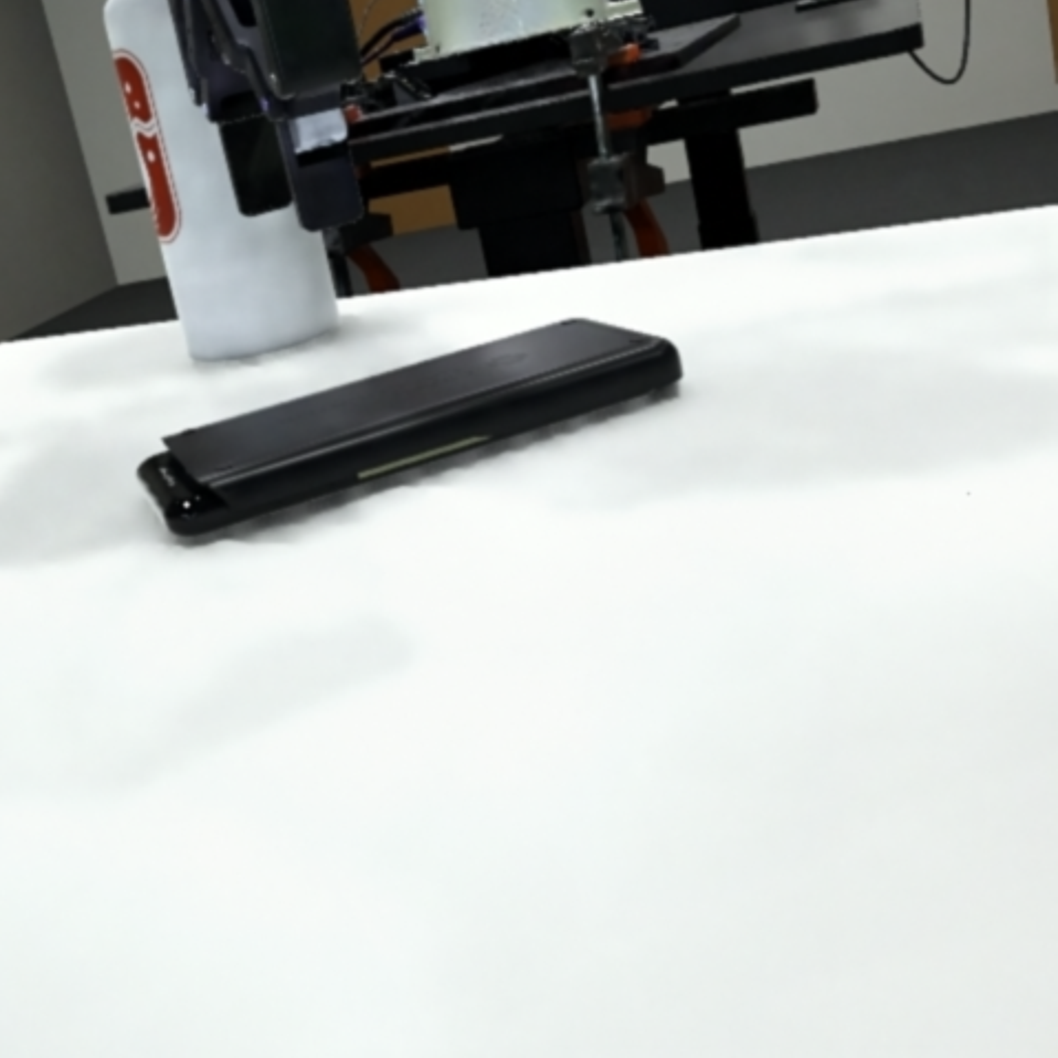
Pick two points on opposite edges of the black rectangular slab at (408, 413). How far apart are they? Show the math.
Real size: about 18.3 cm
Edge pixels: (192, 477), (666, 339)
Apparent size = sqrt((666 - 192)^2 + (477 - 339)^2) = 494 px
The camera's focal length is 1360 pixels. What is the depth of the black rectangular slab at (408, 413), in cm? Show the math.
Distance from the camera = focal length * real size / apparent size = 1360 * 18.3 / 494 = 50.4 cm
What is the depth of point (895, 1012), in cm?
19.4
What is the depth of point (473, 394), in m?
0.490
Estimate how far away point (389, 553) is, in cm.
41.4
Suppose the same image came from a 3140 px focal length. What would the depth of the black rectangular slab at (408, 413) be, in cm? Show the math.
Distance from the camera = focal length * real size / apparent size = 3140 * 18.3 / 494 = 116.3 cm
